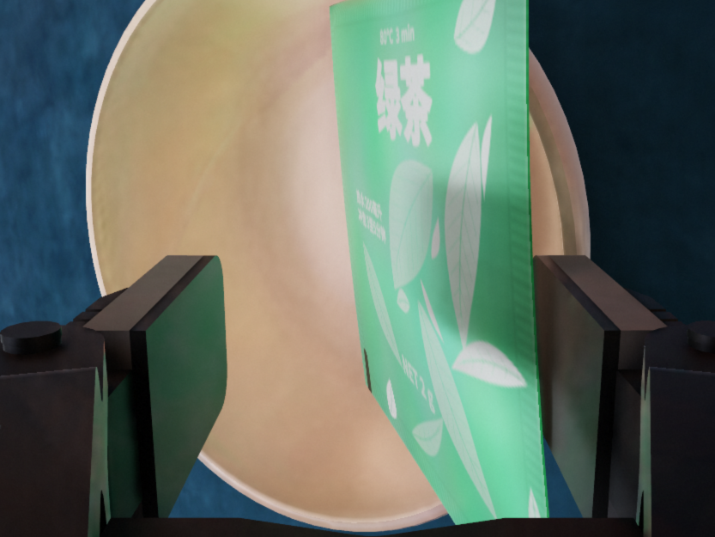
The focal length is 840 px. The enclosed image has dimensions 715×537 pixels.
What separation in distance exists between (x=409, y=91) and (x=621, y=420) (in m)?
0.068

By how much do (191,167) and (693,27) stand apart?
0.119 meters

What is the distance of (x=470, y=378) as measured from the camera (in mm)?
121

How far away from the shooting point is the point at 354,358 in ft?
0.685

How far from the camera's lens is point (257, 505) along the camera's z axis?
0.839 feet

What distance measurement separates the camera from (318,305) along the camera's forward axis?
0.216 m

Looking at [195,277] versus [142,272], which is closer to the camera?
[195,277]

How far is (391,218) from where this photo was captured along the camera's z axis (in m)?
0.146

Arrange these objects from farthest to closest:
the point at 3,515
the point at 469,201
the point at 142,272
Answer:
the point at 142,272 > the point at 469,201 > the point at 3,515

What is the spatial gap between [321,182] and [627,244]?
7.6cm

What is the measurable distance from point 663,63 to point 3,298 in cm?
24.4

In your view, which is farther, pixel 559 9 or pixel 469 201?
pixel 559 9

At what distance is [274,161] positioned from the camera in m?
0.216

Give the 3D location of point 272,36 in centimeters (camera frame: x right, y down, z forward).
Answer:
(-2.0, -5.4, 19.6)

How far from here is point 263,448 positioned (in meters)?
0.191

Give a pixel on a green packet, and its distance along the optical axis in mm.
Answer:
(479, 392), 119 mm

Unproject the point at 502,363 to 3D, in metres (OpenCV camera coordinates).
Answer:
(0.019, 0.013, 0.111)

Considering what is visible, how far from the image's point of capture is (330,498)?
175 millimetres
